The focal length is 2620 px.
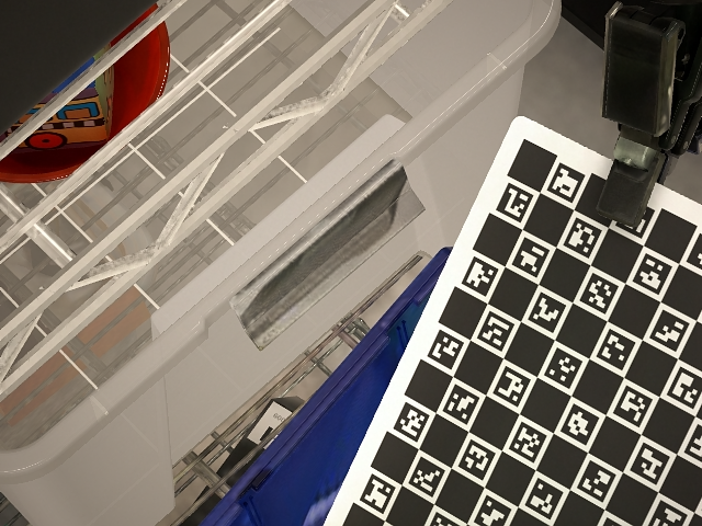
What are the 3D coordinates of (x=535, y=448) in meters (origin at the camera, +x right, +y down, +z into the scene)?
(0.088, 0.089, 1.256)

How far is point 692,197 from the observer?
2348mm

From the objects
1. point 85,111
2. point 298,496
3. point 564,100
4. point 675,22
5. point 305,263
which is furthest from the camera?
point 564,100

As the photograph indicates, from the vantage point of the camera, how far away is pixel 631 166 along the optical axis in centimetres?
123.6

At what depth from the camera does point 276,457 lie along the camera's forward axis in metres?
1.362

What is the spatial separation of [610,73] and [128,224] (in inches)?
22.96

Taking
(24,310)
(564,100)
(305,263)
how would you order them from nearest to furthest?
(24,310)
(305,263)
(564,100)

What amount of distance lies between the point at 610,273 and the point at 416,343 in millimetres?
108

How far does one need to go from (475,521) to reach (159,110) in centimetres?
63.0

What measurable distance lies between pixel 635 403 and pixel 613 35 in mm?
175

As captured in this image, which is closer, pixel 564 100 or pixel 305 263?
pixel 305 263

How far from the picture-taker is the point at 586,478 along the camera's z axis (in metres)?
1.243

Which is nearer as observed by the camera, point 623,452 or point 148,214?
point 148,214

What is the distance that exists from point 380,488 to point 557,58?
118.1 cm

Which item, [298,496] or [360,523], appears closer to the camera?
[360,523]

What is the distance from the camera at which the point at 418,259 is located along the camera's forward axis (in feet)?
5.098

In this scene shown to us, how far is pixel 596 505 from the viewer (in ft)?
4.066

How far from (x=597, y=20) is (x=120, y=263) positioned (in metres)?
1.720

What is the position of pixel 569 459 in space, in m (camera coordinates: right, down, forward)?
(0.104, 0.094, 1.247)

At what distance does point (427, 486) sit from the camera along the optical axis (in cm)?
128.2

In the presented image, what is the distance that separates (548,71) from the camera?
2.417 metres

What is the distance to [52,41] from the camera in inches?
25.43

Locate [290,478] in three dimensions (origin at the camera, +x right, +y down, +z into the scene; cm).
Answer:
(-3.2, 11.4, 139.3)
